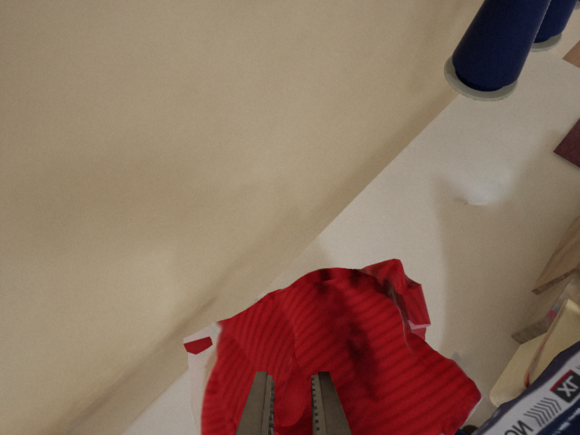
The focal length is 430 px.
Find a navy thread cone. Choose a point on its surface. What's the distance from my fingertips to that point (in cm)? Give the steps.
Where the fingertips would meet: pixel (292, 401), depth: about 17.9 cm
Navy thread cone: pixel (510, 21), depth: about 40.5 cm
Forward = object depth - fingertip depth = 40.5 - 17.9 = 22.6 cm
Right of the fingertips: about 20.7 cm
Down from the fingertips: about -26.3 cm
Total distance = sqrt(forward^2 + right^2 + down^2) = sqrt(22.6^2 + 20.7^2 + (-26.3)^2) = 40.4 cm
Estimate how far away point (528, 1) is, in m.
0.39
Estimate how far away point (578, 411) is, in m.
0.36
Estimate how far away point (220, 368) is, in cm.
23.8
